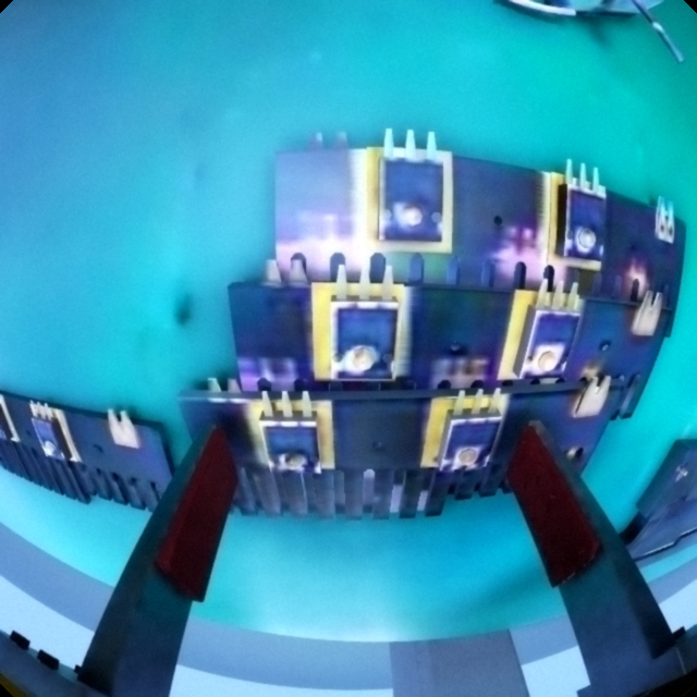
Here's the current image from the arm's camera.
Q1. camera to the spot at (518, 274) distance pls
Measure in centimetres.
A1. 9.0cm.

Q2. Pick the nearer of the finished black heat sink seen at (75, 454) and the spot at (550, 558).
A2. The spot at (550, 558).

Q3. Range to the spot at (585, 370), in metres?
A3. 0.093m.

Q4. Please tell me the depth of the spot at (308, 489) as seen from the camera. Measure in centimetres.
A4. 11.4cm.

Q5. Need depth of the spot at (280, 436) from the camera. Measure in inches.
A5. 3.5in.

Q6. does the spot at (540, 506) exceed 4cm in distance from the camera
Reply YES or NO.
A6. YES.

